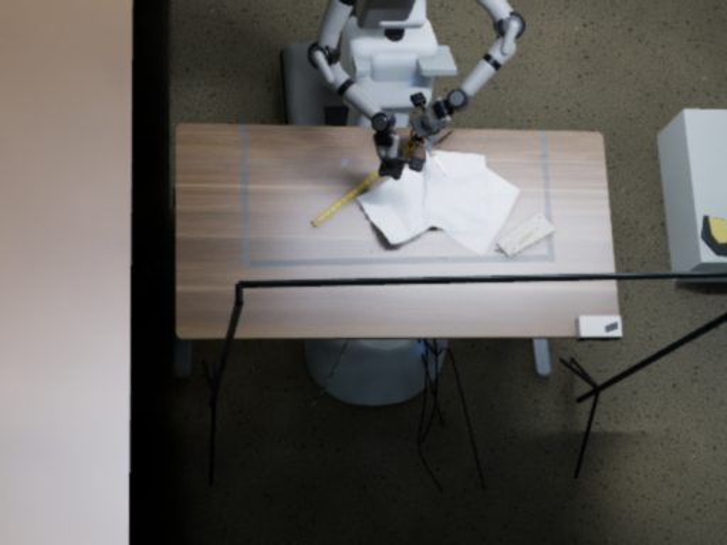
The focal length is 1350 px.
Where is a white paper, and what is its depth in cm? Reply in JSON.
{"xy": [445, 197], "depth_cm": 450.2}
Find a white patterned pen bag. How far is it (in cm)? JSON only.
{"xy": [514, 237], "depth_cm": 450.1}
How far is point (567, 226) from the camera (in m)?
4.56
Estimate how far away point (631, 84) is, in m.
5.71
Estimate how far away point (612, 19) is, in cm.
577.5
